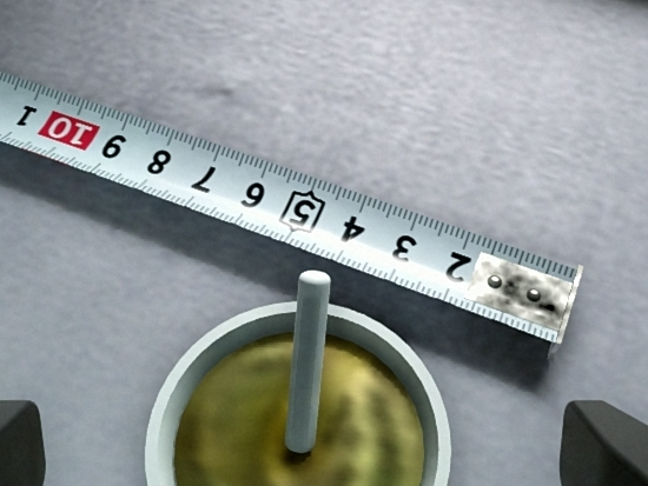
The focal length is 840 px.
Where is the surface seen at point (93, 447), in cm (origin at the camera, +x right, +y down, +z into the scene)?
(-3.8, 3.4, 13.9)

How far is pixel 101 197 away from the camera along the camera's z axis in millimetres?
163

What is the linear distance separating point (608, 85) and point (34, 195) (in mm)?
119

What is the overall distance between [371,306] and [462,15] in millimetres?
74

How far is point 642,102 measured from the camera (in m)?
0.172

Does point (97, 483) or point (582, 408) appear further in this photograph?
point (97, 483)

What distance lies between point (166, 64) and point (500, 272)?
0.276 feet

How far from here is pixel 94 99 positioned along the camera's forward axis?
6.86 inches

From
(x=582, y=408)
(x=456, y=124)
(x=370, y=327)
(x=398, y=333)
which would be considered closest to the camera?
(x=582, y=408)

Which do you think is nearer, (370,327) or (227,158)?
(370,327)

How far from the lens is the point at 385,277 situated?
0.479ft

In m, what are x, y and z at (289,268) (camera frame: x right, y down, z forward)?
(-0.006, 0.005, 0.154)

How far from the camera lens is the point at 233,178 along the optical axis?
0.521 ft

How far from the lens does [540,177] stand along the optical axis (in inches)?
6.44

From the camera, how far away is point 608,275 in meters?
0.153

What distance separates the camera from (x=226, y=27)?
0.183 m

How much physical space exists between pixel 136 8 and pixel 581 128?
100mm
